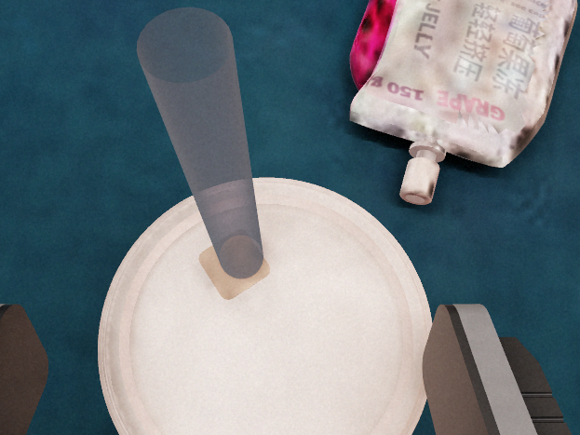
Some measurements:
From where this photo was taken, how far away is the spot at (476, 191)? Report lengths in m. Answer: Around 0.257 m
Out of the spot at (263, 17) and the spot at (500, 74), which is closer in? Answer: The spot at (500, 74)
At what distance from the camera does the straw at (202, 128) appear? Report lengths in m. Answer: Around 0.062 m
What's the depth to the spot at (288, 88)? Report lengths in m. Answer: Around 0.269 m
Say the depth of the spot at (517, 217). Report lengths in m. Answer: Around 0.254 m
What is the distance between the camera and the spot at (125, 74)? Report lengths in m. Answer: Around 0.267 m
From the straw at (202, 128), how far is the spot at (288, 88)? Report lengths in m. Answer: Around 0.215 m
